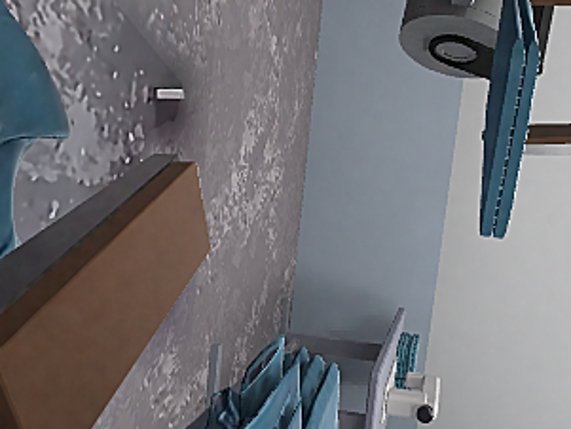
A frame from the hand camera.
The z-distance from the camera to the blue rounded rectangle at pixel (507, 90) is 13cm.
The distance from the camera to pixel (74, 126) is 150cm.
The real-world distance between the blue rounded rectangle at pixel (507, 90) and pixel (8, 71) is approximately 24cm.
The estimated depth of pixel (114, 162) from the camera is 166cm.
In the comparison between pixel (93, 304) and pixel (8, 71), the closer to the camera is pixel (93, 304).
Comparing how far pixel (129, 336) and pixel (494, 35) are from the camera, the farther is pixel (494, 35).
